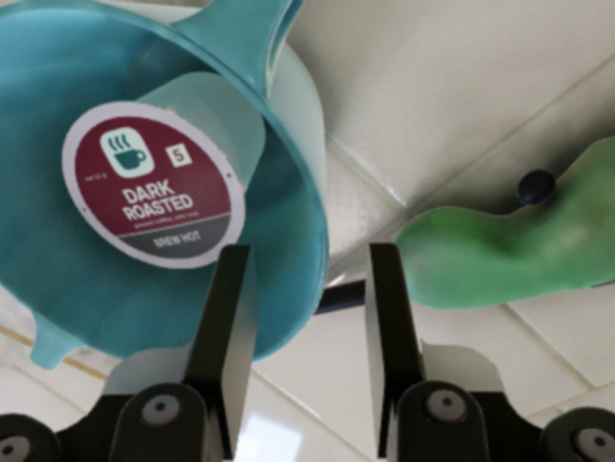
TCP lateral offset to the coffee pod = 4.3 cm left
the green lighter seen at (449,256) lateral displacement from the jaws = 4.1 cm right
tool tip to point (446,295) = 7.1 cm
